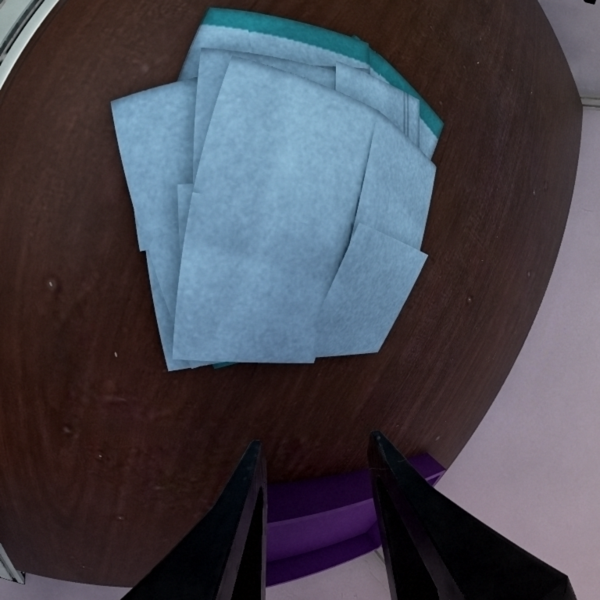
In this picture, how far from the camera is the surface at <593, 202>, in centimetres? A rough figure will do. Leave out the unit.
38
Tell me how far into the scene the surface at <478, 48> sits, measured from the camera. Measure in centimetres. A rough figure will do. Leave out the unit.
19
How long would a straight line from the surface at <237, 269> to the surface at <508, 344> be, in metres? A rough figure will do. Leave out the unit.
0.45
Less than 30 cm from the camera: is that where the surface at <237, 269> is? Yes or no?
Yes
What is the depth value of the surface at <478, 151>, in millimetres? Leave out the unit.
225
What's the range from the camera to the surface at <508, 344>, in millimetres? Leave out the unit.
396
